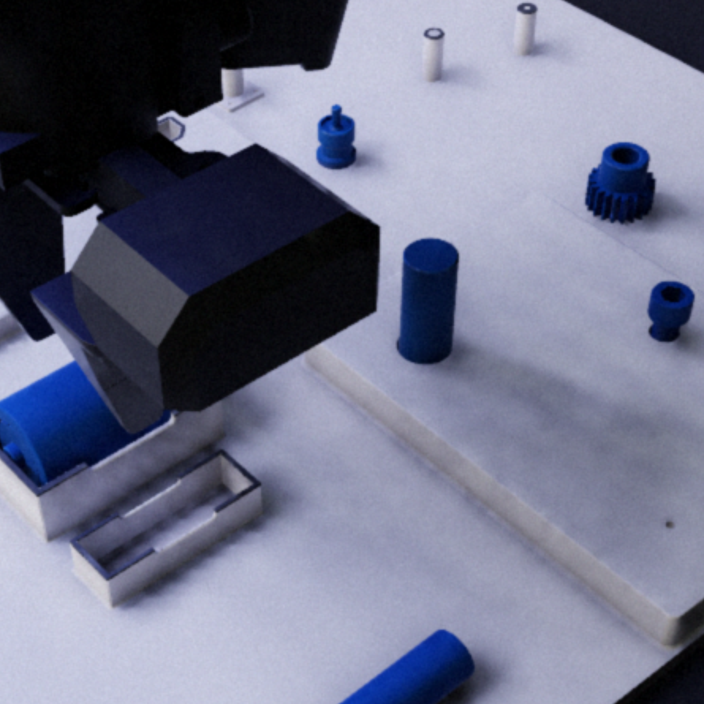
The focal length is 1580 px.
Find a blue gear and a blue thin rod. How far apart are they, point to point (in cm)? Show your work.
Blue gear: at (625, 162), depth ~ 53.9 cm
Blue thin rod: at (450, 662), depth ~ 40.2 cm
Offset in the image plane ~ 17.4 cm
Depth offset = 53.9 - 40.2 = 13.7 cm
Total distance = sqrt(offset in the image plane**2 + depth offset**2) = sqrt(17.4**2 + 13.7**2) = 22.1 cm
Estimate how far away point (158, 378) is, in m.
0.337
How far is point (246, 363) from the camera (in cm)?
34.2
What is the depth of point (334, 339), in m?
0.487
